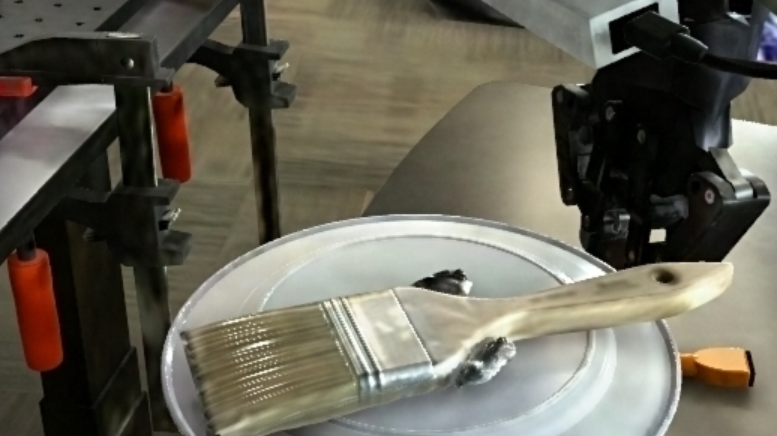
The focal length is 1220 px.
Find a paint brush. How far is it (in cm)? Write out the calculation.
Position in the image: (441, 333)
Edges: (196, 390), (705, 262)
Span in pixels = sqrt((705 - 196)^2 + (390 - 262)^2) = 525 px
True span: about 19.5 cm
Distance from the camera = focal length * true span / span in pixels = 1220 * 19.5 / 525 = 45.3 cm
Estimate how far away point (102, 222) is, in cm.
66.4
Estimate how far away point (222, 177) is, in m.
2.182
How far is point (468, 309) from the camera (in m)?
0.436
